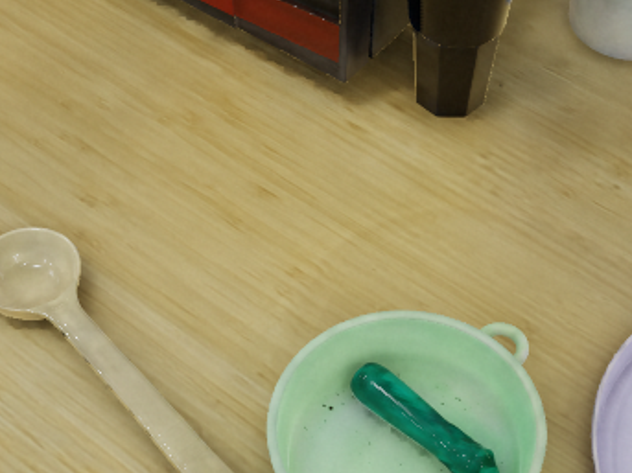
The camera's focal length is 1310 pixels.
> What distance separates the beige spoon @ column 8, row 282 from the camera?
approx. 86.2 cm
> Range to the spot at column 408, row 429?
approx. 77.0 cm
> What's the camera depth reading for the spot at column 443, row 286?
approx. 86.2 cm
